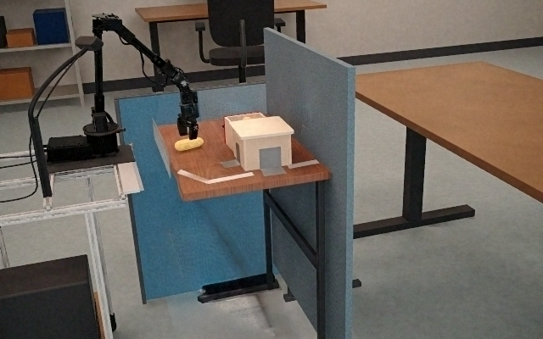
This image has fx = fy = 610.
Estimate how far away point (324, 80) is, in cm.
159.3
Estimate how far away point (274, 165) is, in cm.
167.3
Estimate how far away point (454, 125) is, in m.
1.93
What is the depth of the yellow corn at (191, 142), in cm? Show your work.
Physical size ≈ 9.3 cm
Edge pixels: (174, 146), (203, 140)
Size in the image = √((203 − 174)² + (146 − 140)²) = 30 px
Depth = focal length × physical size / size in the image = 610 × 9.3 / 30 = 189.1 cm
